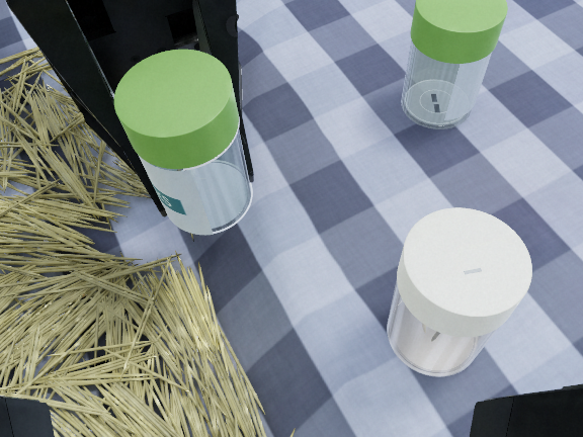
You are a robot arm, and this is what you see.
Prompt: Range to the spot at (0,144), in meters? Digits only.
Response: 0.405

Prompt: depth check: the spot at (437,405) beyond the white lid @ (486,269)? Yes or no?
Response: Yes.

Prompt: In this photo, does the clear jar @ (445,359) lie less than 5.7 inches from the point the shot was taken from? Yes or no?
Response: No.

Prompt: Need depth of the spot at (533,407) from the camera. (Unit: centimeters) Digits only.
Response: 9.1

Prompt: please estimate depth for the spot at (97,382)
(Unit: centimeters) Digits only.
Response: 30.1

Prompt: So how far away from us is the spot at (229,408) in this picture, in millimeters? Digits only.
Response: 293

